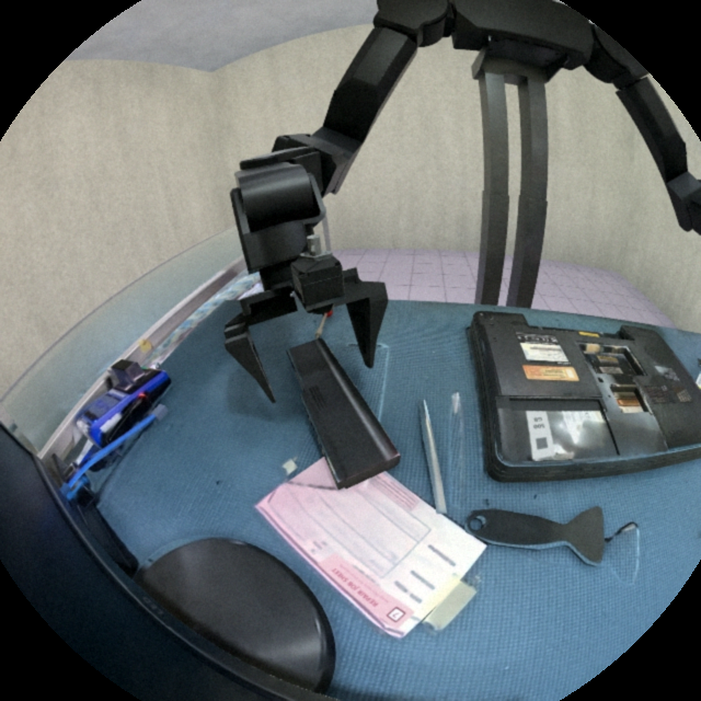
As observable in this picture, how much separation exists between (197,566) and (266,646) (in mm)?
84

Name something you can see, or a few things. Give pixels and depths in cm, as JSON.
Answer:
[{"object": "blue cable", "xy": [98, 456], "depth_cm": 19.7}, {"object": "black laptop battery", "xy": [322, 387], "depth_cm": 30.0}, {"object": "metal tweezers", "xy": [436, 484], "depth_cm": 20.9}, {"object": "pink paper slip", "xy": [404, 578], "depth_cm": 15.1}, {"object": "blue electronic gadget", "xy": [150, 381], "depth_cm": 31.6}, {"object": "black plastic scraper", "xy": [572, 536], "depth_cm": 14.0}]

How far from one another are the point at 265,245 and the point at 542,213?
59.8 centimetres

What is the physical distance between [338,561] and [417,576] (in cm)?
5.9

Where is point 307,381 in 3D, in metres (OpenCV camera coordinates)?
(-0.048, 0.035, 0.309)

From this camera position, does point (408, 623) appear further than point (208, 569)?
No

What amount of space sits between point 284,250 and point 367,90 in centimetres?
37.7

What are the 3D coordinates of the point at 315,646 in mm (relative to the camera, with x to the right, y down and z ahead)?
(-22, 192, 108)

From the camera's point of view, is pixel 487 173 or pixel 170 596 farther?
pixel 487 173

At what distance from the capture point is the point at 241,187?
0.187 metres

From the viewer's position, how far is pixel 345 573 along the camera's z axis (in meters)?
0.159

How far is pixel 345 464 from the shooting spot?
0.722 feet

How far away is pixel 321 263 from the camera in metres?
0.153

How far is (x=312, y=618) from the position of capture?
12.6 cm

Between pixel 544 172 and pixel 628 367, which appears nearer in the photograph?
pixel 628 367

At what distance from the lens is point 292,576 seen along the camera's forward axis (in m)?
0.153

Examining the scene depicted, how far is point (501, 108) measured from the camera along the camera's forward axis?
35.9 centimetres

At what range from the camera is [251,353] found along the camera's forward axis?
0.714 feet
